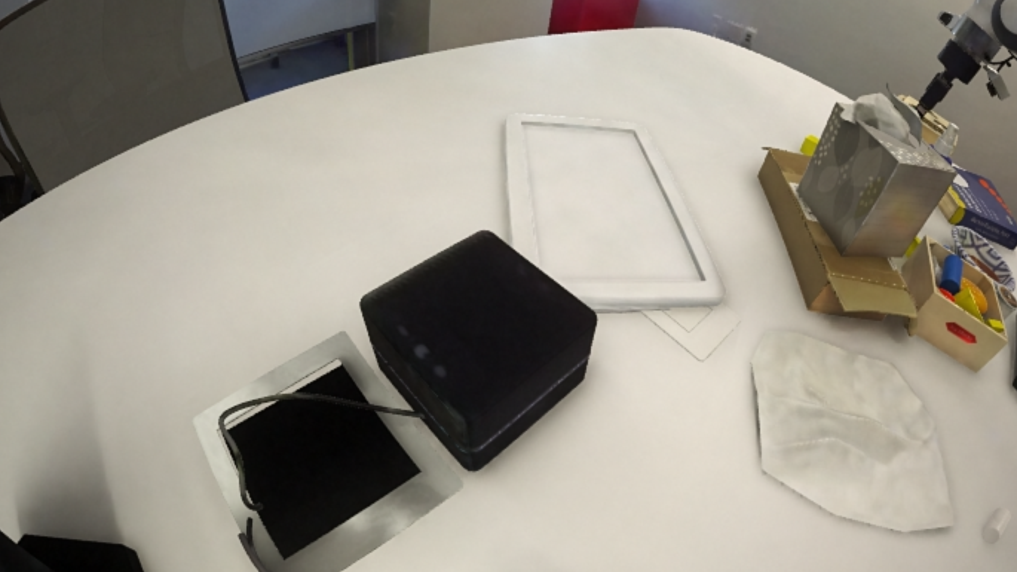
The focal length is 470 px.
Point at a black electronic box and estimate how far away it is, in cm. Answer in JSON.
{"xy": [465, 312], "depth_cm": 28.9}
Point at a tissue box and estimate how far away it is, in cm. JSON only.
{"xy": [882, 155], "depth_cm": 36.5}
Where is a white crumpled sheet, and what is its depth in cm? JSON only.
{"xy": [852, 419], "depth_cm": 33.8}
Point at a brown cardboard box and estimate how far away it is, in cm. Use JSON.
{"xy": [885, 294], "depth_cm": 40.9}
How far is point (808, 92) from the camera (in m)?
0.99
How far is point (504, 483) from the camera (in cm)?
28.5
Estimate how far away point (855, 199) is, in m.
0.41
